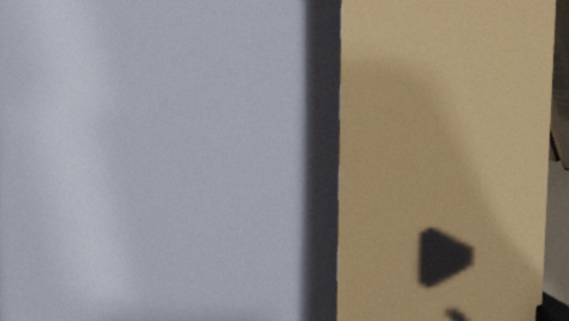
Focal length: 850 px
<question>Where along the depth axis is the point at (400, 91), counting from the camera? No need to be exact. Tell me briefly.</question>
<answer>Depth: 10 centimeters.</answer>
<question>How far into the scene is the point at (416, 86), counting from the camera? No need to be exact. Tell me briefly.</question>
<answer>I'd estimate 10 centimeters.</answer>
<question>How far is the point at (469, 120) from where the picture was taken? No need to be exact. Tell me briefly.</question>
<answer>Depth: 10 centimeters.</answer>
